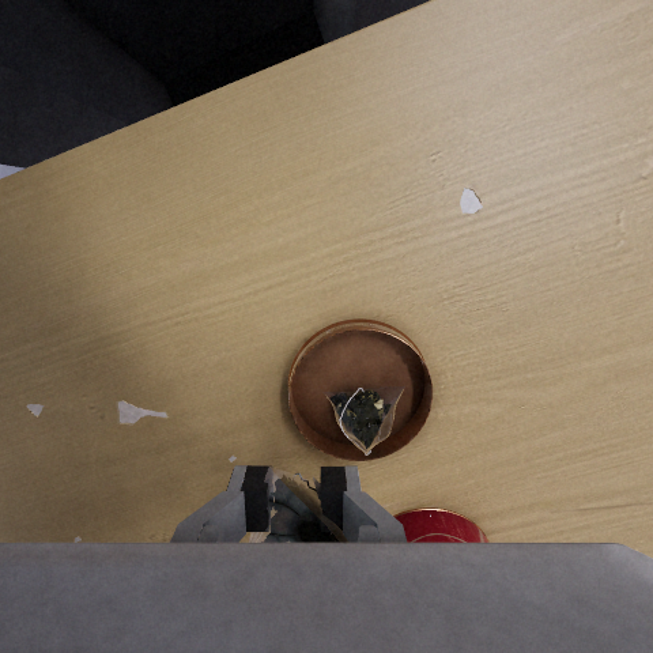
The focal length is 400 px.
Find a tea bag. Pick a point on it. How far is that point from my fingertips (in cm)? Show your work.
Where the fingertips would meet: at (297, 478), depth ~ 16.0 cm
Tea bag: at (377, 415), depth ~ 23.7 cm
Ahead = object depth - fingertip depth = 23.7 - 16.0 = 7.7 cm
Right of the fingertips ~ 4.4 cm
Down from the fingertips ~ -0.8 cm
Distance = sqrt(ahead**2 + right**2 + down**2) = sqrt(7.7**2 + 4.4**2 + (-0.8)**2) = 8.9 cm
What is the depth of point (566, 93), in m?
0.217
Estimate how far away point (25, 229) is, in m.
0.236
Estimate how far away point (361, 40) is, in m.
0.210
